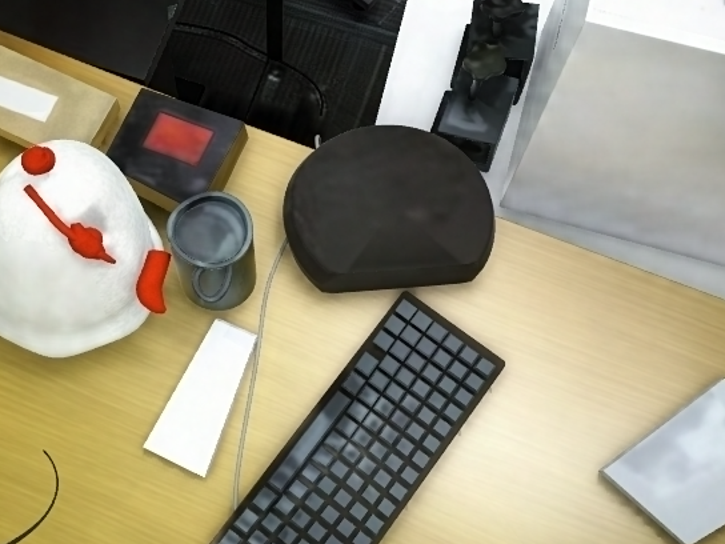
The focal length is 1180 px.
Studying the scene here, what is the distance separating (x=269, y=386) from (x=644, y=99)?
0.451 meters

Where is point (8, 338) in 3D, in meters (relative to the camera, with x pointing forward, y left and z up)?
(1.122, 0.340, -0.064)

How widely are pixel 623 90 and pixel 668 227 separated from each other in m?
0.276

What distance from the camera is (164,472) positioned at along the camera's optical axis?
1.135 meters

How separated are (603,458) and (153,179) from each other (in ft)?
1.720

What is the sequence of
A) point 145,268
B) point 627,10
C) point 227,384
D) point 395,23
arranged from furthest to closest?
point 395,23, point 227,384, point 145,268, point 627,10

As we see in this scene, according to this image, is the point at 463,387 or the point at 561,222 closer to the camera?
the point at 463,387

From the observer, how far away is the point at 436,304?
1.215 metres

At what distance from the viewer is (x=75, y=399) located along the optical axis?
3.793 feet

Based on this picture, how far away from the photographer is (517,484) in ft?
3.781

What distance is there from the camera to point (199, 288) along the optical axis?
1.072 m

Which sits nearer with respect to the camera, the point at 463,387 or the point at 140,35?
the point at 463,387

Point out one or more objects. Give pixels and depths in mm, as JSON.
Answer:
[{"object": "white plush", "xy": [89, 274], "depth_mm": 1043}, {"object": "light grey rectangular slab", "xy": [716, 454], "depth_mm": 1151}, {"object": "beige box", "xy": [48, 102], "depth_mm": 1222}, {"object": "black keyboard", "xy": [411, 375], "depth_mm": 1163}, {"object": "black table clamp", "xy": [481, 119], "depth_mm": 1331}]

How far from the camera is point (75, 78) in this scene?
128.6 cm

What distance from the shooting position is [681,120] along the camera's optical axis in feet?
3.638

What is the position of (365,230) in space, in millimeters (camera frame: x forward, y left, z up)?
(1174, -3, 42)

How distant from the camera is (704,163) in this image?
116.9 centimetres

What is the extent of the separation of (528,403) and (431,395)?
10.2cm
